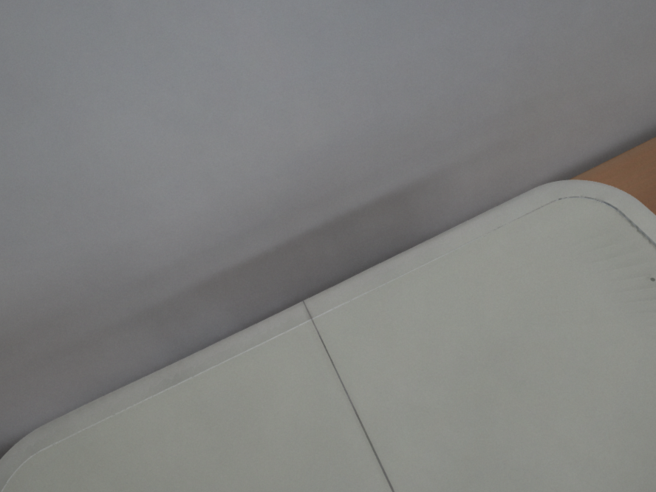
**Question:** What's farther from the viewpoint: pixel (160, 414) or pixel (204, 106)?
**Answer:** Pixel (204, 106)

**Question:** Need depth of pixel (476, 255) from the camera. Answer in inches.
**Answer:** 15.6 inches

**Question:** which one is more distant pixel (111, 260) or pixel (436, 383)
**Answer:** Pixel (111, 260)

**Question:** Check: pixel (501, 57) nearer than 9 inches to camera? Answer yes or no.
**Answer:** No

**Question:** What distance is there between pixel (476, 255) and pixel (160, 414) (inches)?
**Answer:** 10.3 inches

